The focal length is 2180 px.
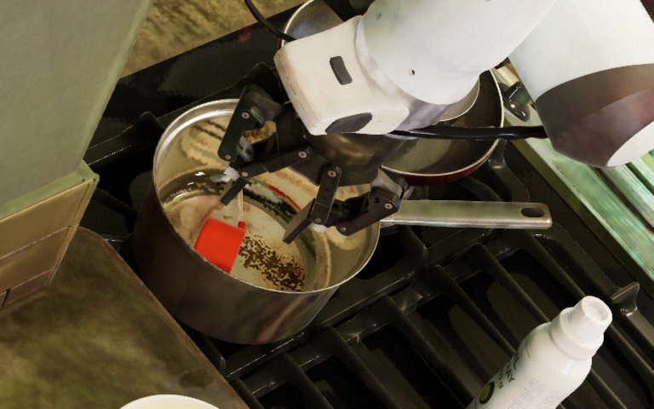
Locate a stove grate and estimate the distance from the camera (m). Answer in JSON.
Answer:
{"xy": [381, 310], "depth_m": 1.735}

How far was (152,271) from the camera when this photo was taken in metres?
1.62

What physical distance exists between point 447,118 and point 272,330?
11.85 inches

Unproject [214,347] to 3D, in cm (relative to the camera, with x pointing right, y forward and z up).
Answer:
(-8.5, 163.5, -10.7)

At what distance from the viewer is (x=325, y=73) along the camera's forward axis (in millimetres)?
1436

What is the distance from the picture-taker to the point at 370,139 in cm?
148.5

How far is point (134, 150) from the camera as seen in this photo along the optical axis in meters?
1.77

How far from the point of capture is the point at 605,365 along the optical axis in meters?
1.85

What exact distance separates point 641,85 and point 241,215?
15.06 inches

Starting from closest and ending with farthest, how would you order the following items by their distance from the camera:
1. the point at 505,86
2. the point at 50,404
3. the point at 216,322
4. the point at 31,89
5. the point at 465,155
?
the point at 31,89
the point at 50,404
the point at 216,322
the point at 465,155
the point at 505,86

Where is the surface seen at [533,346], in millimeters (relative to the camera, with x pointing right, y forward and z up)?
(150, 1583, -103)

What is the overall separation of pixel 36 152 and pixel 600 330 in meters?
0.46

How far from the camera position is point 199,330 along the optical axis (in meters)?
1.63

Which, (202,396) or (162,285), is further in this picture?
(162,285)

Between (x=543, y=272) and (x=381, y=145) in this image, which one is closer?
(x=381, y=145)

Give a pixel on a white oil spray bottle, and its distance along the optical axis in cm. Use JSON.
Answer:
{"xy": [582, 328], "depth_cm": 155.9}

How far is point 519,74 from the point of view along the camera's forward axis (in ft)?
4.82

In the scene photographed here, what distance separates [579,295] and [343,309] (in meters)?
0.21

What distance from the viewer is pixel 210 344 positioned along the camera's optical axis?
5.366 feet
